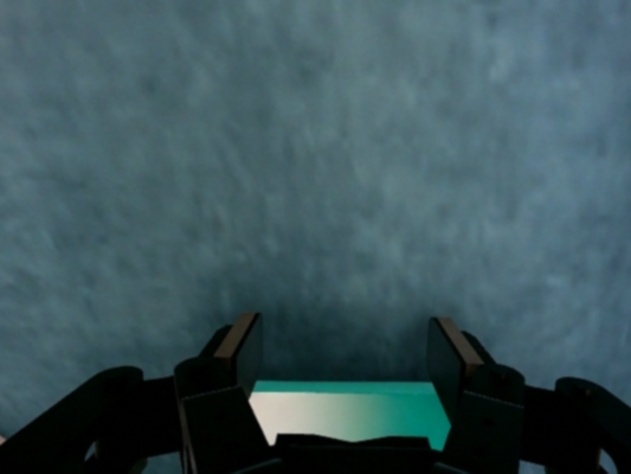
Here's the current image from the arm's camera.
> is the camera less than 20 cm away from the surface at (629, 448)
yep
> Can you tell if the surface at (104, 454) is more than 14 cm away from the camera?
nope
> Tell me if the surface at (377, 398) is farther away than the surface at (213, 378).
yep
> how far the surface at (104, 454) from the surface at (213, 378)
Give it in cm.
3.0 cm
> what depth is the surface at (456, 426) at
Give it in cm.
Depth: 7.4 cm.
